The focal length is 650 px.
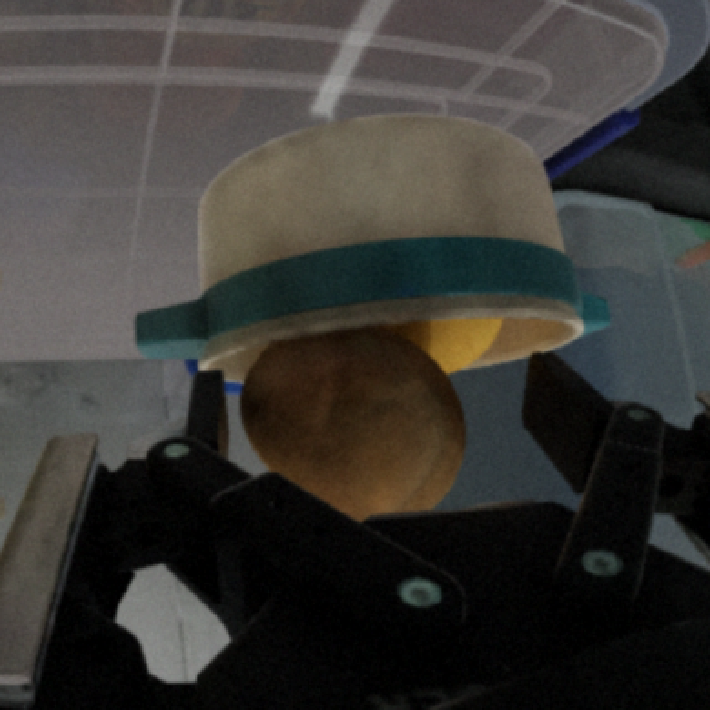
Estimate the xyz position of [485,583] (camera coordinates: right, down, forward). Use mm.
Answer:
(19, 32, 87)

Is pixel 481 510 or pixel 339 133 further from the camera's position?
pixel 339 133

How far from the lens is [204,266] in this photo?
0.614 ft

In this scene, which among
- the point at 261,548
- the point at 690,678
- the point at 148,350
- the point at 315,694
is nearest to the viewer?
the point at 690,678

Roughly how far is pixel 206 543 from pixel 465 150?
114 mm

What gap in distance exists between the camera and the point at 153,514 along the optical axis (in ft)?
0.36

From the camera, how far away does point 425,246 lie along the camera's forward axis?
15.1 centimetres

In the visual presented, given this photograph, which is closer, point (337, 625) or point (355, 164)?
point (337, 625)

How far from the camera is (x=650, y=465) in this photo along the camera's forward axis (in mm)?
102

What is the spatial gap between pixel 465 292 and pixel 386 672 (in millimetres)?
97

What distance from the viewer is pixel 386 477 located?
13.5 cm

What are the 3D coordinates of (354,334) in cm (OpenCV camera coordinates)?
(0.0, -0.5, 15.0)

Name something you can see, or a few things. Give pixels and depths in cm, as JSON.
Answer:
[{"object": "cream container", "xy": [437, 199], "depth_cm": 15.6}]

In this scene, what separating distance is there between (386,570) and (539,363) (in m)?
0.10

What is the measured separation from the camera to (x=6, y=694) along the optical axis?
2.35 inches

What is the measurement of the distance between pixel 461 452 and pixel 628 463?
5.3cm

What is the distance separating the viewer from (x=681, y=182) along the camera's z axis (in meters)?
0.37

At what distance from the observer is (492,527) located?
0.10 metres
